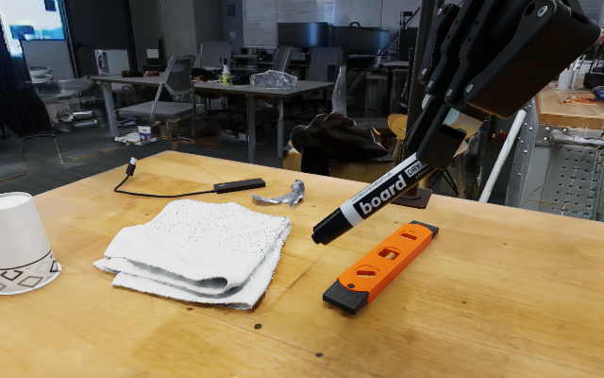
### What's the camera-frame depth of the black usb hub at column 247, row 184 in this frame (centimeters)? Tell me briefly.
Roughly 72.6 cm.

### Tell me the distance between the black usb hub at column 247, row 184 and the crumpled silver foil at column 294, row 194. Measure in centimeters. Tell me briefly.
It's about 9.4 cm.

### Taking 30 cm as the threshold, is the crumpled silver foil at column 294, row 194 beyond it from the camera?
Yes

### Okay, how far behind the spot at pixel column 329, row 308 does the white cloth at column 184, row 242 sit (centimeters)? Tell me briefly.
By about 10.3 cm.

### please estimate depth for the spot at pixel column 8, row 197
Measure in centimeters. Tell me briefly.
Roughly 44.7 cm.

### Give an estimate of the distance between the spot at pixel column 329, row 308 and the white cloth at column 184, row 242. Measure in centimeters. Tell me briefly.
Estimated: 21.9 cm.

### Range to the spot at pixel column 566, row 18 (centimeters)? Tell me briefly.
It's roughly 17.2 cm from the lens.

